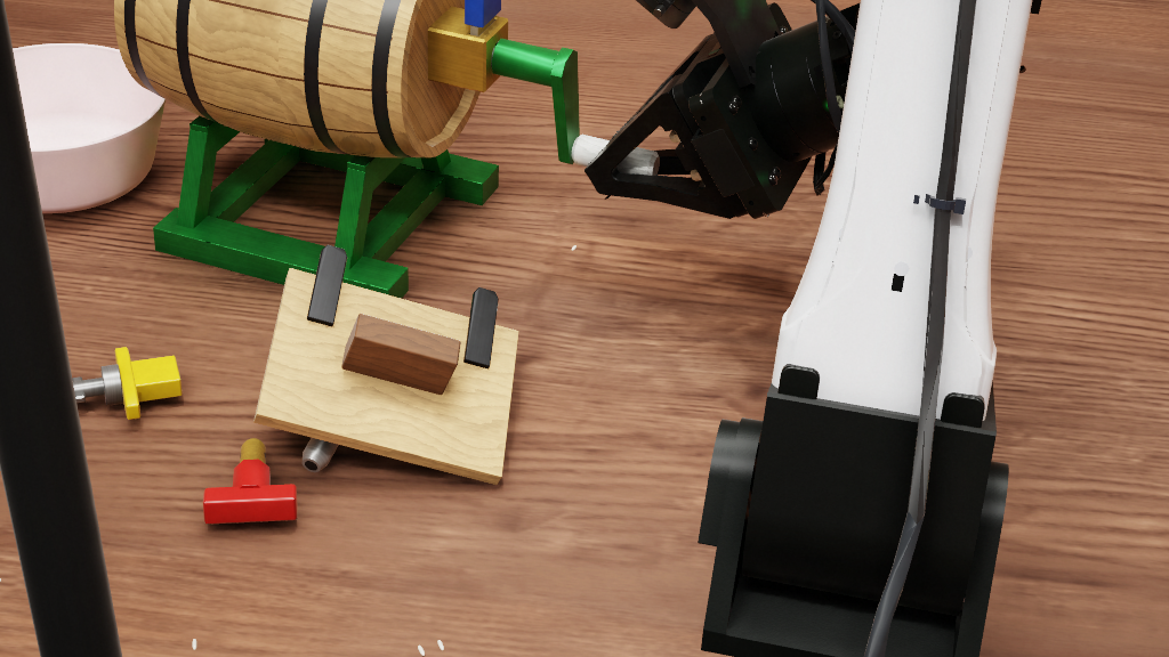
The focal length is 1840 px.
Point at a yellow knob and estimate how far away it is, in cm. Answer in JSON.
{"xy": [130, 376], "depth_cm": 82.5}
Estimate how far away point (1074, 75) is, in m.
1.15
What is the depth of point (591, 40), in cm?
115.9
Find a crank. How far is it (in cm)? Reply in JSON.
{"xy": [558, 64], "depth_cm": 86.0}
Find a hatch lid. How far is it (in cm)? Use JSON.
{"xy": [400, 387], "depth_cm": 80.3}
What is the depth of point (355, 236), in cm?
90.2
